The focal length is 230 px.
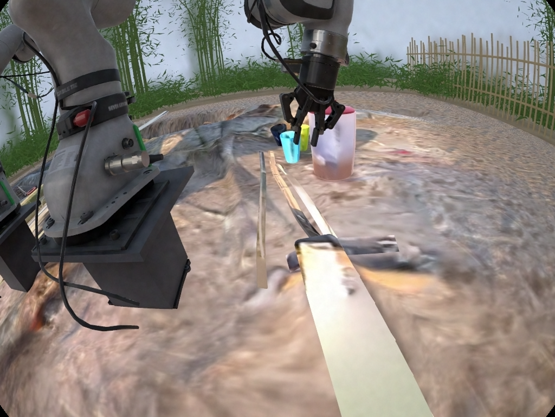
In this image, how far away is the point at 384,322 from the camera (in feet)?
0.783

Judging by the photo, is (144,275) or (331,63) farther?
(331,63)

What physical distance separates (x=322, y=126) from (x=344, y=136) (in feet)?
0.589

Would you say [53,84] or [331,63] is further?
[331,63]

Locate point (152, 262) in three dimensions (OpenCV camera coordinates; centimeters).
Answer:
(-18.8, 8.1, 30.9)

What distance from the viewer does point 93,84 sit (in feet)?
0.708

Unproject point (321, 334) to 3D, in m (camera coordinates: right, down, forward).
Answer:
(0.051, 0.146, 0.243)

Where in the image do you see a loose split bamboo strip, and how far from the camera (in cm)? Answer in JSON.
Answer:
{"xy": [325, 230], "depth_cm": 43.7}

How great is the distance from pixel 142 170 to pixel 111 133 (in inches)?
3.23

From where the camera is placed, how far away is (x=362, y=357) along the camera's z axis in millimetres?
211

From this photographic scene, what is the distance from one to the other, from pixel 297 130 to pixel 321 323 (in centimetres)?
35.6

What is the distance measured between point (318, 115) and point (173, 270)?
0.405 meters

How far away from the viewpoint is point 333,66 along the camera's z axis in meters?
0.369

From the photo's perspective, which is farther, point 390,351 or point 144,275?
point 144,275

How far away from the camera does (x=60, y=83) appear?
7.41 inches

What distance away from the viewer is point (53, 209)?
8.14 inches

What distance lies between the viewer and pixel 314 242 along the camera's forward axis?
36.0 cm

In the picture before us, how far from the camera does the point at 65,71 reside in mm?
182
